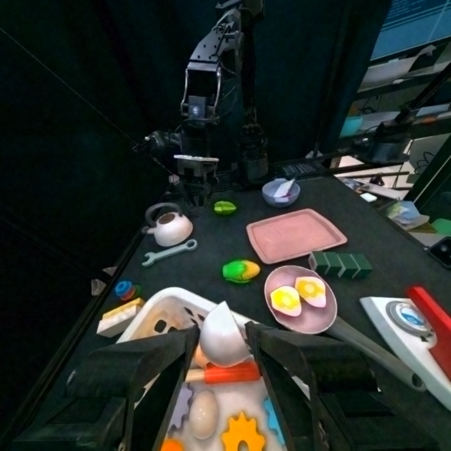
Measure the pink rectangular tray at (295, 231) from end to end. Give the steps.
Real size ~ 22.5 cm
Opposite edges: (252, 246), (332, 224)
Size in pixels = sqrt((332 - 252)**2 + (246 - 224)**2) = 83 px
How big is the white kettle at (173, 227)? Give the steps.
Real size ~ 14.2 cm
Opposite edges: (146, 210), (189, 237)
Size in pixels = sqrt((189 - 146)**2 + (237 - 210)**2) = 51 px
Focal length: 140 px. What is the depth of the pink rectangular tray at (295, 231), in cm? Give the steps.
Depth = focal length * real size / size in pixels = 140 * 22.5 / 83 = 38.0 cm
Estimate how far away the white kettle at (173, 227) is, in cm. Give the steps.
Depth = focal length * real size / size in pixels = 140 * 14.2 / 51 = 39.0 cm
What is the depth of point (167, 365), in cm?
6.4
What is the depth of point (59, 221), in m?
0.297
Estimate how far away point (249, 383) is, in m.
0.203
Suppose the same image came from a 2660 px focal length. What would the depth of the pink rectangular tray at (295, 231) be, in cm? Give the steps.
Depth = focal length * real size / size in pixels = 2660 * 22.5 / 83 = 721.1 cm
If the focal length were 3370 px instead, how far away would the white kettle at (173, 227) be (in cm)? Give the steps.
Depth = focal length * real size / size in pixels = 3370 * 14.2 / 51 = 938.3 cm
